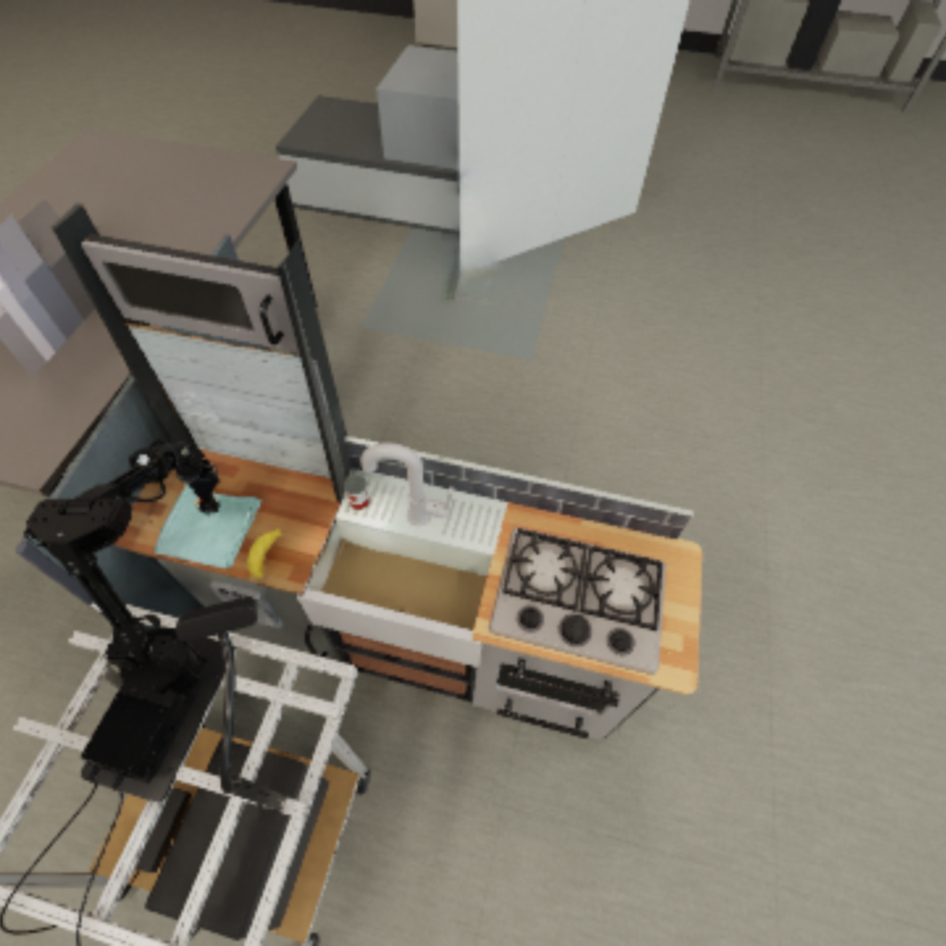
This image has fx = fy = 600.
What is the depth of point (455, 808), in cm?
134.9
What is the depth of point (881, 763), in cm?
141.2
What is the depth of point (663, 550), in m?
1.130
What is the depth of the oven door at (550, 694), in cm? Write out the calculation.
Actual span ≈ 31.2 cm
Opposite edges: (475, 675), (627, 714)
Span in the image = √((627 − 475)² + (714 − 675)²) = 157 px
Depth = focal length × actual span / span in the image = 600 × 31.2 / 157 = 119.2 cm
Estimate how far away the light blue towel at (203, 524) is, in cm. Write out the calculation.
Actual span ≈ 15.7 cm
Opposite edges: (168, 516), (246, 534)
Span in the image = √((246 − 168)² + (534 − 516)²) = 80 px
Depth = focal length × actual span / span in the image = 600 × 15.7 / 80 = 117.8 cm
